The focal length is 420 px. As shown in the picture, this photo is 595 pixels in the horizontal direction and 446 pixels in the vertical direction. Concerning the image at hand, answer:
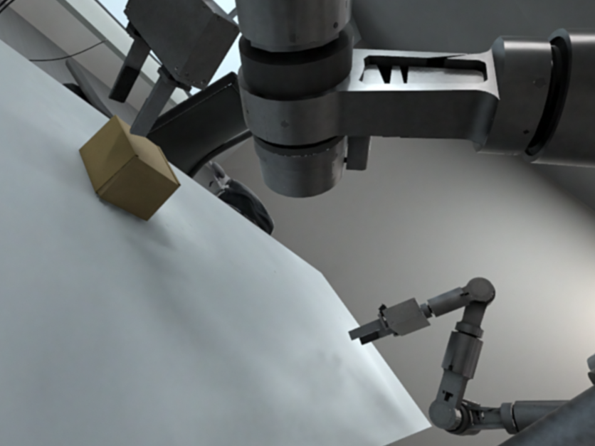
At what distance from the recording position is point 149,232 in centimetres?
63.0

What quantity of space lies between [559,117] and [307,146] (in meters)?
0.135

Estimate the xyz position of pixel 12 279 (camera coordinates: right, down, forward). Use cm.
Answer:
(-23.9, 4.7, 32.6)

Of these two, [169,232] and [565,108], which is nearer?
[565,108]

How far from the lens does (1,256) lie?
0.332 m

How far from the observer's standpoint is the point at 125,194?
583 mm

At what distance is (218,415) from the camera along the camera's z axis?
45.8cm

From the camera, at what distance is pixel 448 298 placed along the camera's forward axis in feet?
3.526

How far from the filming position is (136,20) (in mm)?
506

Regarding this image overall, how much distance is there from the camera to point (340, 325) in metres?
1.487

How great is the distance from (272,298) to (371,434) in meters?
0.349

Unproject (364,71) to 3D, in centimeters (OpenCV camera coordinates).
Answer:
(4.1, -9.7, 27.6)

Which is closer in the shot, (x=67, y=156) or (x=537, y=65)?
(x=537, y=65)

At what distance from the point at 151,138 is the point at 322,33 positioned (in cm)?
130.9

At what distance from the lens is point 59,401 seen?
0.289 m

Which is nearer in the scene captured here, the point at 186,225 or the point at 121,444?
the point at 121,444

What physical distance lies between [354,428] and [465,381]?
357 mm
